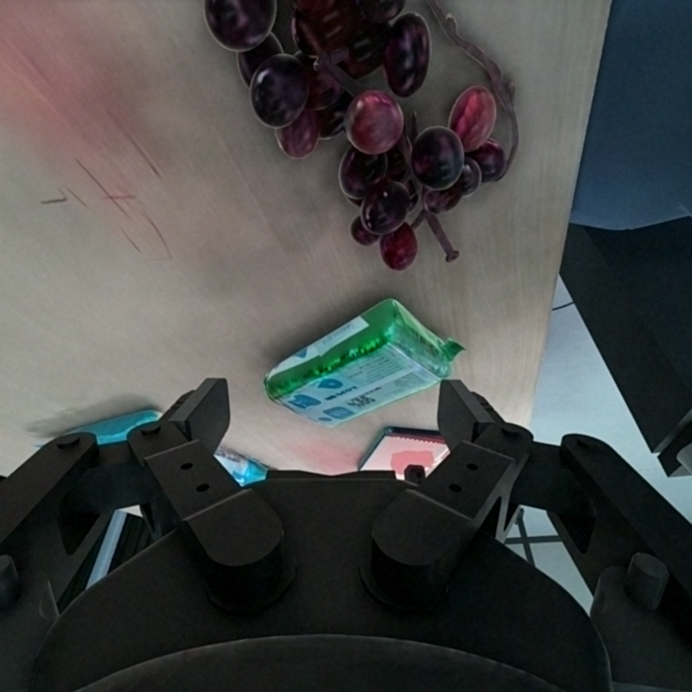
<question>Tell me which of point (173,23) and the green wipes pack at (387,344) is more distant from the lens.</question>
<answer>the green wipes pack at (387,344)</answer>
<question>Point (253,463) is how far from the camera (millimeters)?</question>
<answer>about 457 millimeters</answer>
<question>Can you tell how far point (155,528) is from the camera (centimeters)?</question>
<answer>about 8.8 centimeters</answer>
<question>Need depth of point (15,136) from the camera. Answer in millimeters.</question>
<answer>about 154 millimeters</answer>
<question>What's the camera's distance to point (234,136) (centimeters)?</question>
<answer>about 15.3 centimeters</answer>
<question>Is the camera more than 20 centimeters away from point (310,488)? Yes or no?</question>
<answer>no</answer>
